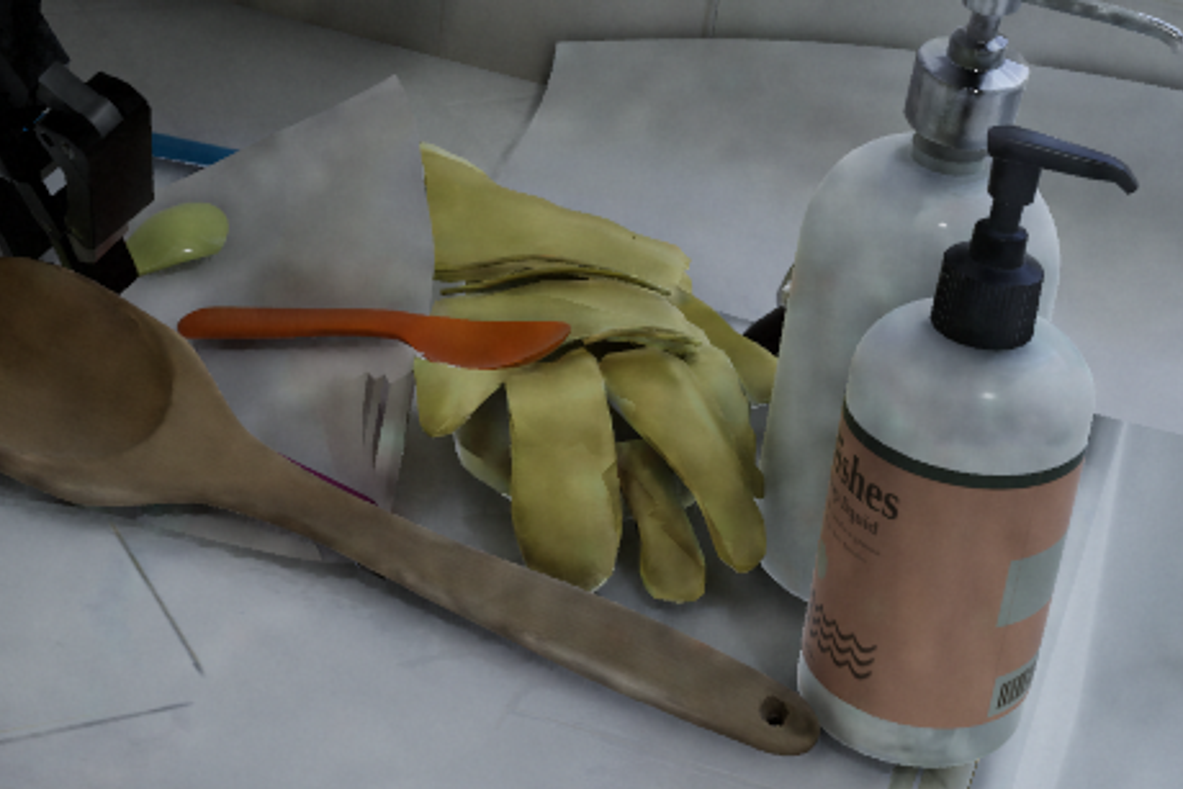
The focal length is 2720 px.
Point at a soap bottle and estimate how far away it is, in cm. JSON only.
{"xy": [919, 558], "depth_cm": 72.8}
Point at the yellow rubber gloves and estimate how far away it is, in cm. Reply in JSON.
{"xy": [641, 399], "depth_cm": 81.8}
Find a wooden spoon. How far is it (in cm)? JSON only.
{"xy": [81, 379], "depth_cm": 84.0}
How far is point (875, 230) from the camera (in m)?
0.761
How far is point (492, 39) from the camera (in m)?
1.106
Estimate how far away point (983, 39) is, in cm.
75.0
